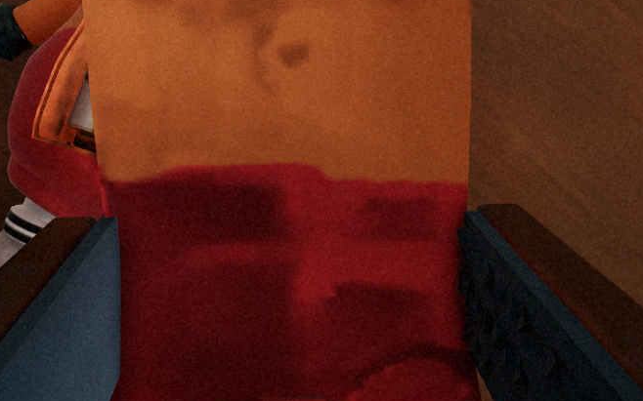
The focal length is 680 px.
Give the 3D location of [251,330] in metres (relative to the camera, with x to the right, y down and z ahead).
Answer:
(-0.010, 0.018, 0.094)

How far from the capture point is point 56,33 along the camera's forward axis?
18.7cm

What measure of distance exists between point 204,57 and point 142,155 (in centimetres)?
1.5

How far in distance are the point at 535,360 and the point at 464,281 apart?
2.6 cm

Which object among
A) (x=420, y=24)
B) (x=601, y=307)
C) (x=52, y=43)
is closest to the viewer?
(x=601, y=307)

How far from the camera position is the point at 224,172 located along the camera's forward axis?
0.09 metres

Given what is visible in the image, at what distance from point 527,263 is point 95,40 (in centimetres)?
5.8

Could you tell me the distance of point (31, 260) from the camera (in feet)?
0.25

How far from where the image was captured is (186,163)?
91 millimetres

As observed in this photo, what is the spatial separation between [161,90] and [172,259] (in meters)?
0.02

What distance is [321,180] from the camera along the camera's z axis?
0.09 metres

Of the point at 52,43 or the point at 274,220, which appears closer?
the point at 274,220

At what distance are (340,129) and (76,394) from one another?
46 mm

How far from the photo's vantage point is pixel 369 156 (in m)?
0.09

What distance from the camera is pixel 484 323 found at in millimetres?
81

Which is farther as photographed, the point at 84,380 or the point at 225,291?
the point at 225,291

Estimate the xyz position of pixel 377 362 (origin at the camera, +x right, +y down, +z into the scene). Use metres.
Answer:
(0.008, 0.022, 0.094)

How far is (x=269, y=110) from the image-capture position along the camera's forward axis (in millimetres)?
91

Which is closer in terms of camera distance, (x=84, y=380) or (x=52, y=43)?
(x=84, y=380)

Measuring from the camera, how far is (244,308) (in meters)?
0.09

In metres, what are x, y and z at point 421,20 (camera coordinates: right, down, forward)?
(0.013, -0.023, 0.087)

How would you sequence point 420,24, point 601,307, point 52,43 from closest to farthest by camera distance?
point 601,307
point 420,24
point 52,43
